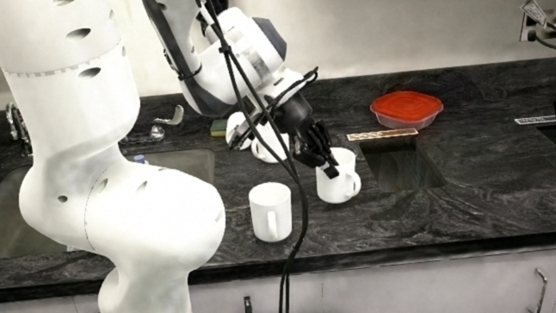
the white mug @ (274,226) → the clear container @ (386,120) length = 56.4 centimeters
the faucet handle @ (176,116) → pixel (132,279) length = 80.5 centimeters
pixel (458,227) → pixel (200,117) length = 75.8 centimeters
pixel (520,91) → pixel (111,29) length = 130.7 centimeters
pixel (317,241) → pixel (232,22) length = 41.9 centimeters
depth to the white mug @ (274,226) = 88.9 centimeters
